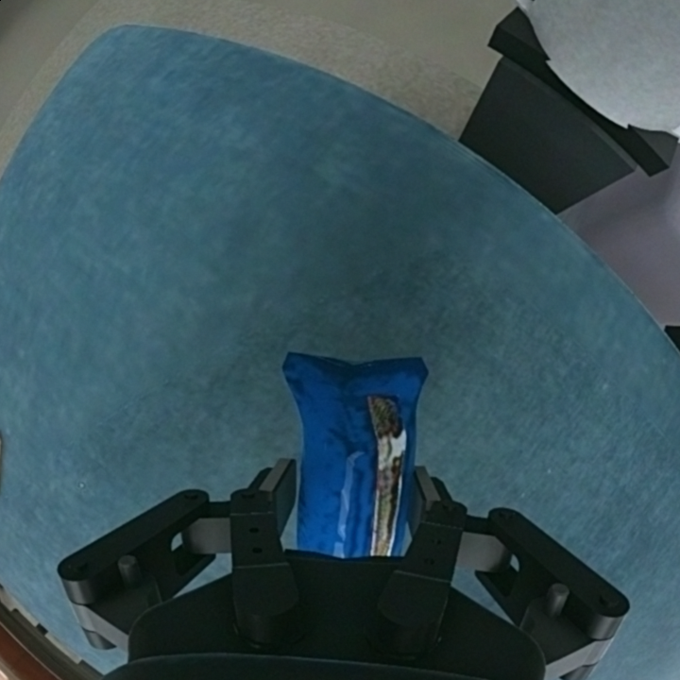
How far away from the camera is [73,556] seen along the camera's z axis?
59mm

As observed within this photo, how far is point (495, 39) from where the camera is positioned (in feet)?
0.647

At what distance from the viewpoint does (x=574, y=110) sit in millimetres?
206

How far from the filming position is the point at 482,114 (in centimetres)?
28.8

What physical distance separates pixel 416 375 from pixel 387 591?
102mm

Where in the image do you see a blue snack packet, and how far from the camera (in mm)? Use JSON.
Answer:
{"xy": [351, 515], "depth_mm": 121}

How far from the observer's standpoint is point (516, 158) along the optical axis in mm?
315

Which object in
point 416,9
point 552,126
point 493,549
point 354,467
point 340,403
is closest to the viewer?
point 493,549

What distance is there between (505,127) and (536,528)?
13.53 inches

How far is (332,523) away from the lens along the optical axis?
0.123 meters

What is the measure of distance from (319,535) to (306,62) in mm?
1319

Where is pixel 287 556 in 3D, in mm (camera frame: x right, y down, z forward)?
(-13, 53, 77)

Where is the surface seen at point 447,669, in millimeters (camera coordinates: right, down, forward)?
(18, 55, 40)

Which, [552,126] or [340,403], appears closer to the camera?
[340,403]

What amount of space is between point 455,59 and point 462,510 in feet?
4.449

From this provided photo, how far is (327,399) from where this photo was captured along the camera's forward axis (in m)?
0.139

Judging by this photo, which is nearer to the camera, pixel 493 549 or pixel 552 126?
pixel 493 549

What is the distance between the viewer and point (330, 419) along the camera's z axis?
0.129 meters
